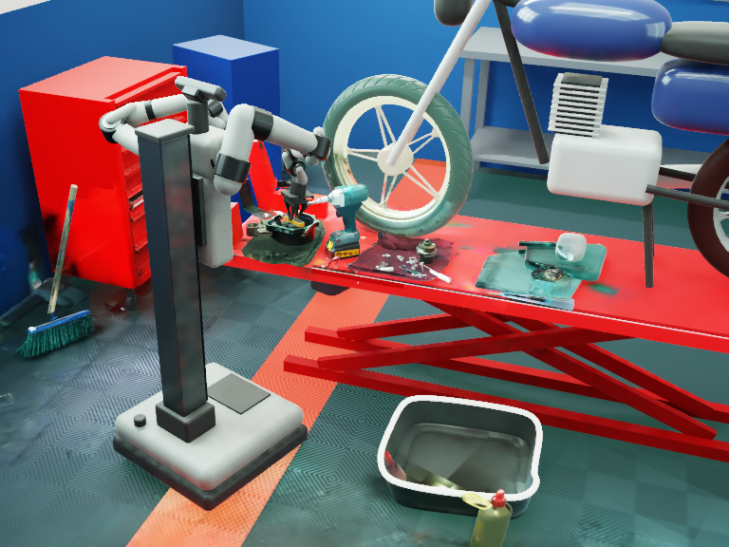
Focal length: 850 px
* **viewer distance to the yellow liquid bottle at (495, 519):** 2.55 m
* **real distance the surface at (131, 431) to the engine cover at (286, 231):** 0.85 m
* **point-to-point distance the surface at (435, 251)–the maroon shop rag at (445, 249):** 0.10 m
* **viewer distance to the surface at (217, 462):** 2.69 m
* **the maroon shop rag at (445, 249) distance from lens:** 2.99 m
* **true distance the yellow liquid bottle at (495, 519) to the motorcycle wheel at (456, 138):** 1.22 m
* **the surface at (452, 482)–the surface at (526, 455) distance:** 0.30 m
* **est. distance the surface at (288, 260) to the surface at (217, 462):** 0.71 m
